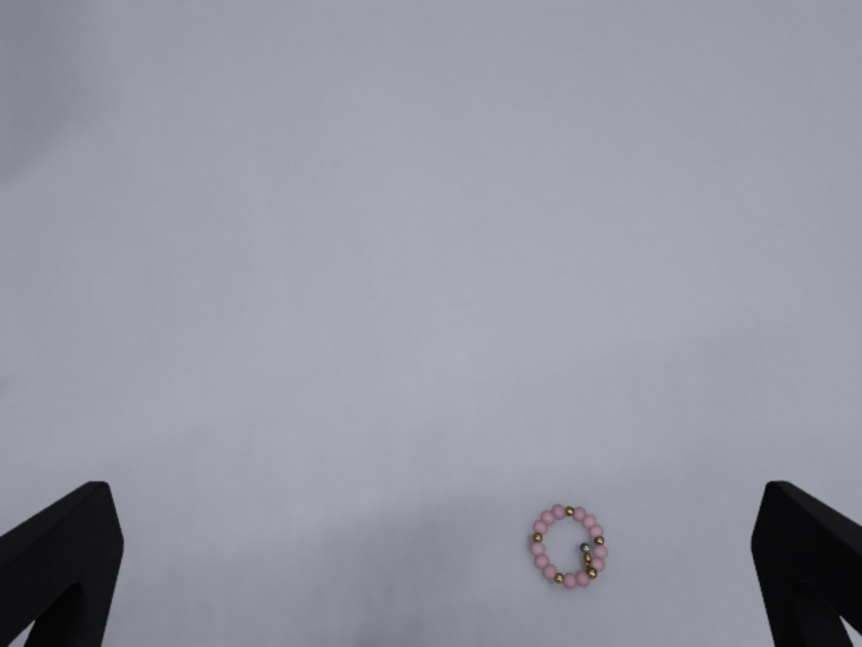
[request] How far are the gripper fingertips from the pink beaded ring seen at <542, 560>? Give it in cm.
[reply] Something like 14.7 centimeters.
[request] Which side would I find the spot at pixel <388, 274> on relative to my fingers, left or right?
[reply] Easy: left.
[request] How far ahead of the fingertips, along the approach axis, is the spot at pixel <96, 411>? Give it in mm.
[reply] Something like 122 millimeters.
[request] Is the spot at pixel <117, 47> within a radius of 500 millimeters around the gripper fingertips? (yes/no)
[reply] yes
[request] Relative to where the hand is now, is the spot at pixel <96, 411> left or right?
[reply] Confirmed: left.
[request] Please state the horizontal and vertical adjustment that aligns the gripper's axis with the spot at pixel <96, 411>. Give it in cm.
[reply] Go 11.1 centimeters to the left and 7.4 centimeters down.
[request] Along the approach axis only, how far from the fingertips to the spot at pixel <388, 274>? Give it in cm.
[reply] 17.9 centimeters along the approach axis.
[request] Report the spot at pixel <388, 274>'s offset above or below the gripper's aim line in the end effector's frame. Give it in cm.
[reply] The up/down move of the end effector in its own frame that lines it up with the spot at pixel <388, 274> is 5.3 centimeters down.
